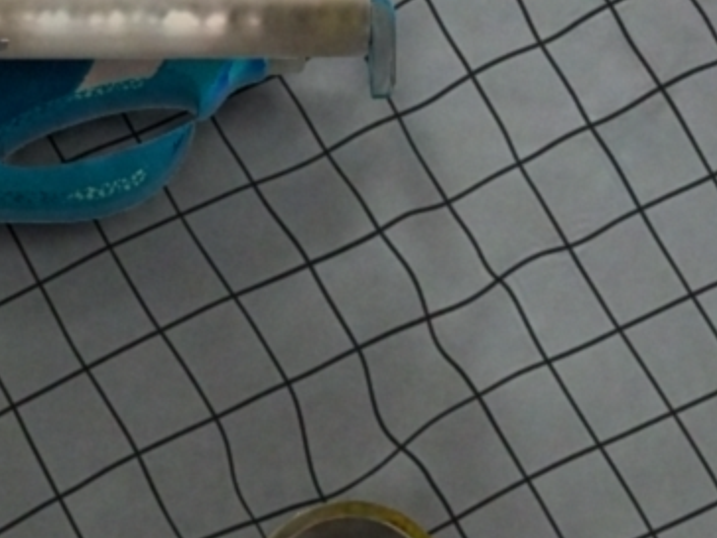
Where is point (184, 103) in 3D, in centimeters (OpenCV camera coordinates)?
(-8.0, -7.6, 133.8)

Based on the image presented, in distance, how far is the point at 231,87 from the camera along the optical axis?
4.401ft

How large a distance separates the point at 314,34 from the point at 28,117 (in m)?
0.14

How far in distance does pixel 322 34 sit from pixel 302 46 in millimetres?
11

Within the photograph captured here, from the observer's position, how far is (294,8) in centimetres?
128.0

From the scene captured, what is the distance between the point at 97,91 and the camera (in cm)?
131.9

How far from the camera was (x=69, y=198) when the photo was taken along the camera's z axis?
130.2 centimetres

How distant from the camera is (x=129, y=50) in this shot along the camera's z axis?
1.28m

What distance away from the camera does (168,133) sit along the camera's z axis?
1.32 metres

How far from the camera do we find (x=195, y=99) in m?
1.33

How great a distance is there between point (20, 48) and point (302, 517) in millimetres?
241

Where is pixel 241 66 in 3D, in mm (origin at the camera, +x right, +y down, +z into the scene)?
(-54, -93, 1331)

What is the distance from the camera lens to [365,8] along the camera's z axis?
128.3 centimetres

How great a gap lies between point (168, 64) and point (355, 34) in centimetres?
9.1
